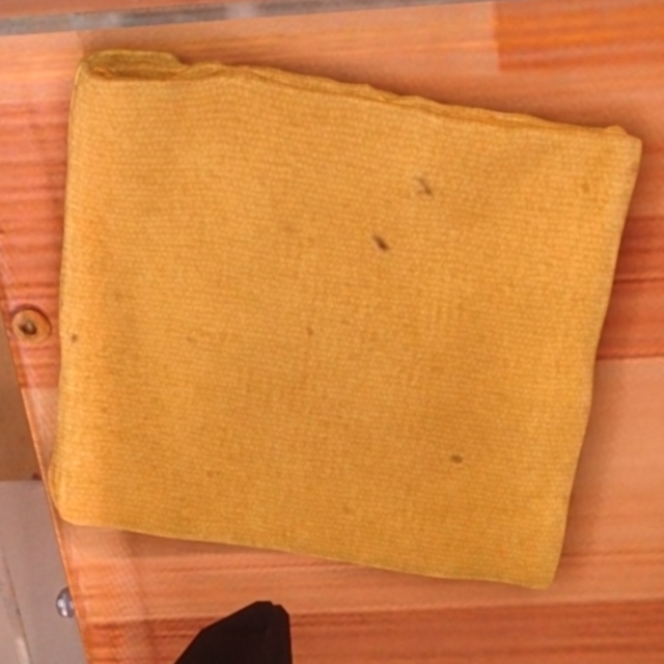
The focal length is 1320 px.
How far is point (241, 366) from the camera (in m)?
0.256
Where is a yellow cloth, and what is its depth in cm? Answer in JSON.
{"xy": [243, 299], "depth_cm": 25.0}
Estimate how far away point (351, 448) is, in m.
0.262
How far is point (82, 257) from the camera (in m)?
0.248
